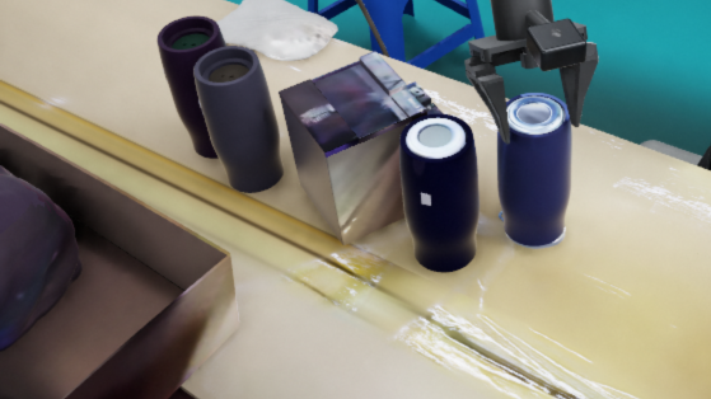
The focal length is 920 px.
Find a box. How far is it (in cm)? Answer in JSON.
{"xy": [364, 173], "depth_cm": 100.7}
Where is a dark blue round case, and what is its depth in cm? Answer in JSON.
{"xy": [523, 196], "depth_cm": 97.1}
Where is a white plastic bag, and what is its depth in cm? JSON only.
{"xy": [246, 27], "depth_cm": 136.3}
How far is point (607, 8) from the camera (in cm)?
261.5
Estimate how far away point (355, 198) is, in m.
1.025
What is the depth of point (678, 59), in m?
2.429
